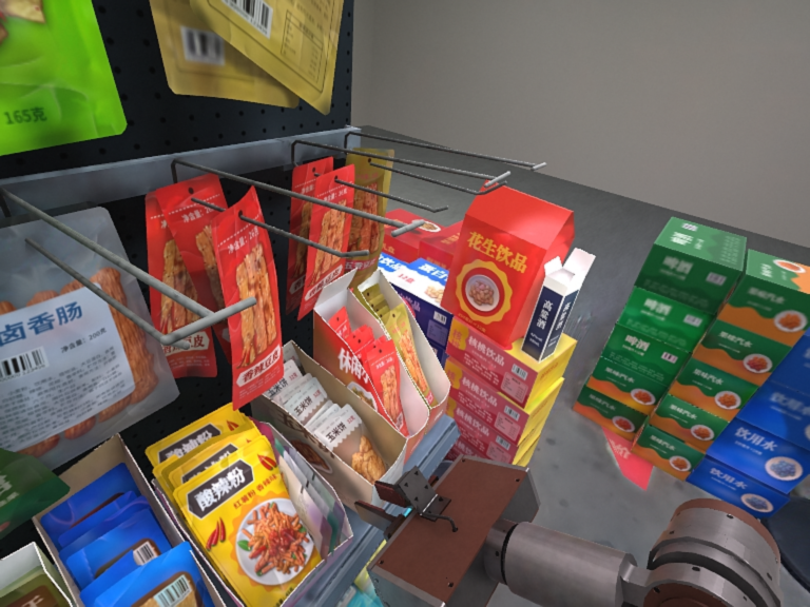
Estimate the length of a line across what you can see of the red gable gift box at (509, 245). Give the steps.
Physical size ≈ 36.8 cm
Edges: (472, 327), (533, 196)
Size in the image = √((533 − 472)² + (327 − 196)²) = 145 px
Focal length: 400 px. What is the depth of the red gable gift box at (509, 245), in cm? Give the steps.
Depth = focal length × physical size ÷ size in the image = 400 × 36.8 ÷ 145 = 101.5 cm
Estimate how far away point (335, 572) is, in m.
0.515
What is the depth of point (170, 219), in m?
0.382
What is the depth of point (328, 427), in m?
0.583
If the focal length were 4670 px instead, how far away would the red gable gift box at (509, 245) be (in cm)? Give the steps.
Depth = focal length × physical size ÷ size in the image = 4670 × 36.8 ÷ 145 = 1185.2 cm
